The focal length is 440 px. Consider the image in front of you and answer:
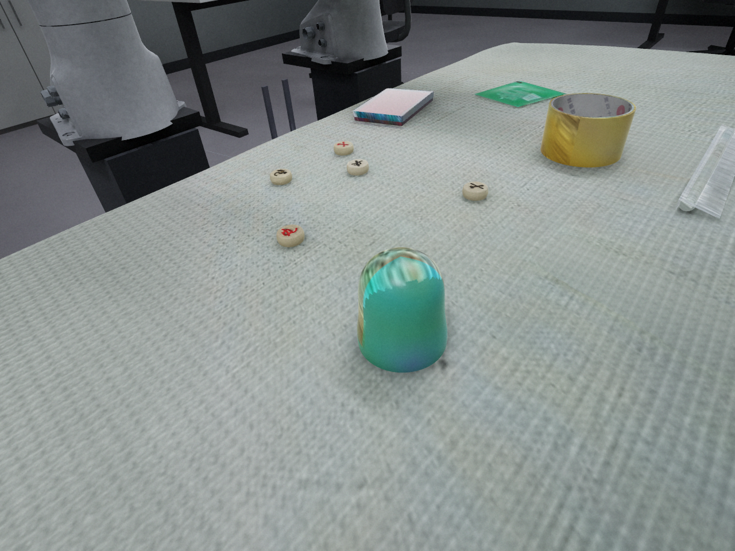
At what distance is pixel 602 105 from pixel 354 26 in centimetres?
54.1

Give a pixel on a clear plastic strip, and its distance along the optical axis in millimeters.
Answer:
(719, 179), 427 millimeters

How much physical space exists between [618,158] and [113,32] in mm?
632

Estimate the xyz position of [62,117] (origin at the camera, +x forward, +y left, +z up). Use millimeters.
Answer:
(610, 427, 221)

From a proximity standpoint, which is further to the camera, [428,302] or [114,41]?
[114,41]

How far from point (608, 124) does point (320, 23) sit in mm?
641

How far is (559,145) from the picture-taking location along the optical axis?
0.483 m

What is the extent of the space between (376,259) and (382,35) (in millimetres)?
802

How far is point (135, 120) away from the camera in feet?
1.981

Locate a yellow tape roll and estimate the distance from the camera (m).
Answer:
[603,135], 0.457 m

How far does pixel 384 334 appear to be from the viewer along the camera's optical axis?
0.857 ft

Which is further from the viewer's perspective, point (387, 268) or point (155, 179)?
point (155, 179)

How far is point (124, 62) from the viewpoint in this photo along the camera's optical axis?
0.575 meters

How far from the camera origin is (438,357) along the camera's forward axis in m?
0.281

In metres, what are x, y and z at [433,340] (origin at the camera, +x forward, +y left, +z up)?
(0.268, -0.041, -0.040)

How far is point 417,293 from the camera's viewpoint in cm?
24.6

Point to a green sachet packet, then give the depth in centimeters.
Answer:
(514, 93), 68.0 centimeters

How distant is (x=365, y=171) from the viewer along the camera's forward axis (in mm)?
501

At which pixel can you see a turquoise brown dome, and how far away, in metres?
(385,290), 0.247 metres

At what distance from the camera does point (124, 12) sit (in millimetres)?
565

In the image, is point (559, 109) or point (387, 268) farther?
point (559, 109)
